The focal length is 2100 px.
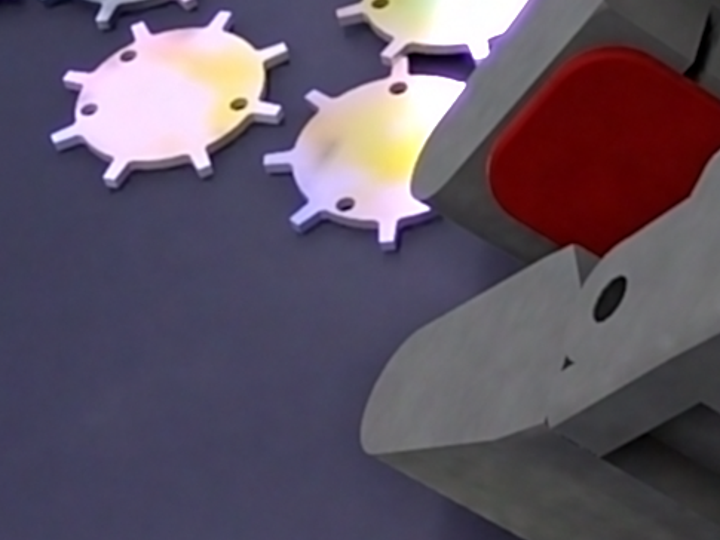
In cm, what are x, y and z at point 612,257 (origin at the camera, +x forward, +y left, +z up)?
(23.6, -2.8, 0.1)

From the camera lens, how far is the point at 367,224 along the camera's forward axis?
1.120 feet

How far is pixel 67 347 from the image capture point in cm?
33.8

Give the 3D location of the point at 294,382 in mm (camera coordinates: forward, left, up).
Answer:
(323, 10, -17)

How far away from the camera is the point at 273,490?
309mm

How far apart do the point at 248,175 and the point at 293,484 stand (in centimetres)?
6.9

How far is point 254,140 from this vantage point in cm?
36.4

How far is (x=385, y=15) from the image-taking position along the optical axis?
1.225 ft

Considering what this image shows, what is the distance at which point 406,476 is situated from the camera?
12.02 inches

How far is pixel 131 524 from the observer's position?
30.9cm

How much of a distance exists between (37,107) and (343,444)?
10.6 cm

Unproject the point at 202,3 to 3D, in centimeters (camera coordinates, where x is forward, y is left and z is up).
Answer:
(39.3, 2.9, 5.0)

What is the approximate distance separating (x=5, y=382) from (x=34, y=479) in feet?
0.074

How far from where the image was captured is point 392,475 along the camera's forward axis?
0.306 meters

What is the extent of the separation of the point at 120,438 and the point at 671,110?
0.098m

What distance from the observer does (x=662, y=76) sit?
0.285 meters
